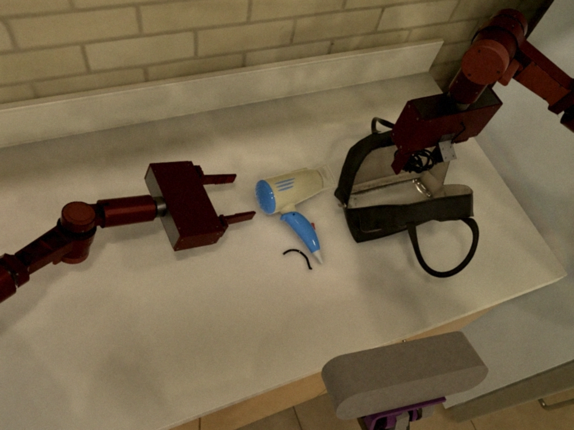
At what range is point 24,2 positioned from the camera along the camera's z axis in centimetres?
76.6

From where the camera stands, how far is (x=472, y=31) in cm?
125.8

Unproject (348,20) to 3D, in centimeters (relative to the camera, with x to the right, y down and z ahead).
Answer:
(13.7, -43.0, 106.3)

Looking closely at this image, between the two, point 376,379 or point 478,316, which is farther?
point 478,316

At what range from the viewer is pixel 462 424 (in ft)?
5.708

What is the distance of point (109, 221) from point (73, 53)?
34.3 cm

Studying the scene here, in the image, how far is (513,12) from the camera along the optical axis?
0.621m

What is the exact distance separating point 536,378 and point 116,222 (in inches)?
45.00

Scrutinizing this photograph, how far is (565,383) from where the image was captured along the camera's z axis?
46.63 inches

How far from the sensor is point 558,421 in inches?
70.88

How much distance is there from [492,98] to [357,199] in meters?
0.355

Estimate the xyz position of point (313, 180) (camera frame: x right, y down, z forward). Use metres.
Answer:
(0.055, -0.073, 0.998)

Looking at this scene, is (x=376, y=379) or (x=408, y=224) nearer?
(x=376, y=379)

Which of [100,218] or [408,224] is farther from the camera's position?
[408,224]

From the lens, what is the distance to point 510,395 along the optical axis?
54.53 inches

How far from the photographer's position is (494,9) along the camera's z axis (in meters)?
1.215

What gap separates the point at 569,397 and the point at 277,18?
1.797m
